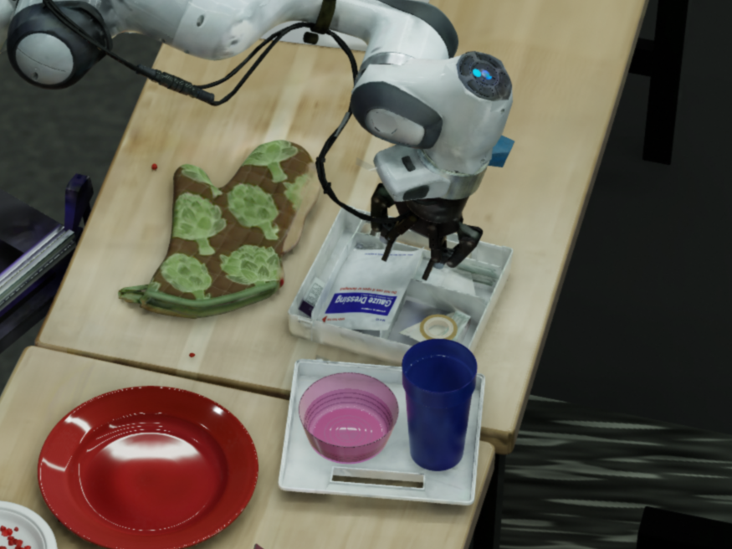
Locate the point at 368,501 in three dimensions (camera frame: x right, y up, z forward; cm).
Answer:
(0.3, -26.8, 433.3)

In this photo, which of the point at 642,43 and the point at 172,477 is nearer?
the point at 172,477

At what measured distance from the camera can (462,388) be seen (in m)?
4.253

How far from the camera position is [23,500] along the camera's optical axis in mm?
4325

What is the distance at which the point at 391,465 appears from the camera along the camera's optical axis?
4368mm

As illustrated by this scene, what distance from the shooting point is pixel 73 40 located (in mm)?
4160

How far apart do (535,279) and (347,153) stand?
0.323 meters

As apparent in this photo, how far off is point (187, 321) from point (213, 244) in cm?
11.7

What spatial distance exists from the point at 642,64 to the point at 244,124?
4.333 ft

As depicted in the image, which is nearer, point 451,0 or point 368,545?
point 368,545

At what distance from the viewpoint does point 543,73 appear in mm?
4850

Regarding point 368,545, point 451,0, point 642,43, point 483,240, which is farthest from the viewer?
point 642,43

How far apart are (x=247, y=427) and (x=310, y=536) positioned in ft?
0.608

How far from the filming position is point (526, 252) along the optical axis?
181.95 inches

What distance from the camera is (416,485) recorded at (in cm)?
435.1

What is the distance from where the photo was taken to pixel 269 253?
4574 millimetres

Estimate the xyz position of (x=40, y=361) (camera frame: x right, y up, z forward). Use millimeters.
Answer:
(-396, -106, 4478)
